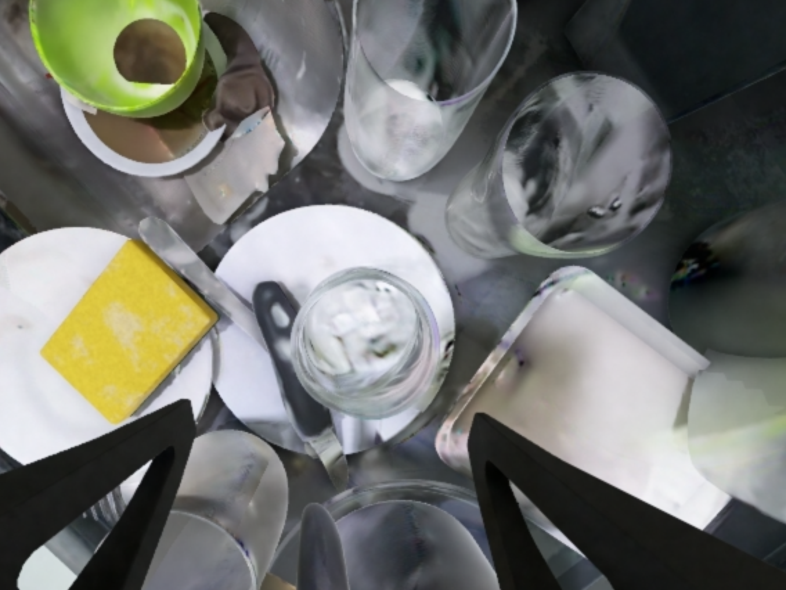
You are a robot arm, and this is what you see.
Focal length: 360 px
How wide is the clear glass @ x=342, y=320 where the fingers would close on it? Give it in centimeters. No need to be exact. 7
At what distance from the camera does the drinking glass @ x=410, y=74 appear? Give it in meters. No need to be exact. 0.24
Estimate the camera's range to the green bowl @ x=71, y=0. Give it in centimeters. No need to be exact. 35
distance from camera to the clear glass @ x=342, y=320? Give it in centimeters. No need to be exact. 27
